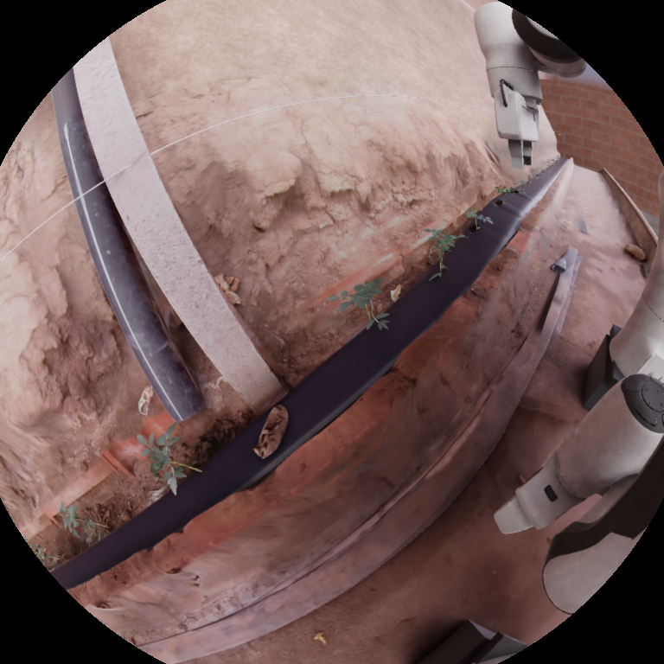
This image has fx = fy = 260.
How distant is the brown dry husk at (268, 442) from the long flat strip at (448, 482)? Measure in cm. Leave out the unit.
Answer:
30.6
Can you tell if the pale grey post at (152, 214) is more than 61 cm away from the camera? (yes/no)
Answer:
no
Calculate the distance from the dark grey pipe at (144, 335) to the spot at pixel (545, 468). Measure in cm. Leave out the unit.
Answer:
59.0
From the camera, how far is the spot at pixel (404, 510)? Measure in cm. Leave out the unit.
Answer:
33.6
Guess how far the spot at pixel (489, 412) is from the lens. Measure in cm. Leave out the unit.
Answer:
41.5
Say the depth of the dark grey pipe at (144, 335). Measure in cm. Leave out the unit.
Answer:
34.0
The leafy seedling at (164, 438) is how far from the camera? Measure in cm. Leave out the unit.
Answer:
30.9
